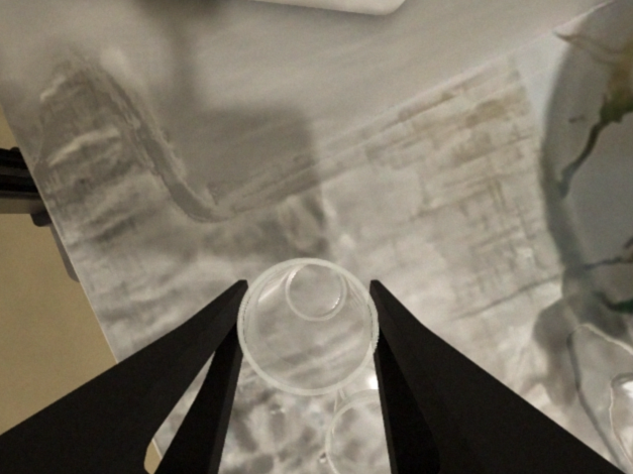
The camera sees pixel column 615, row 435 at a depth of 152 mm.
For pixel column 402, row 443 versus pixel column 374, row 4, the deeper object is pixel column 374, row 4.
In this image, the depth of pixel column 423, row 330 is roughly 67 mm.
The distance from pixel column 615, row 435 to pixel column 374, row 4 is 274 mm.
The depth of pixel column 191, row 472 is 75 mm.
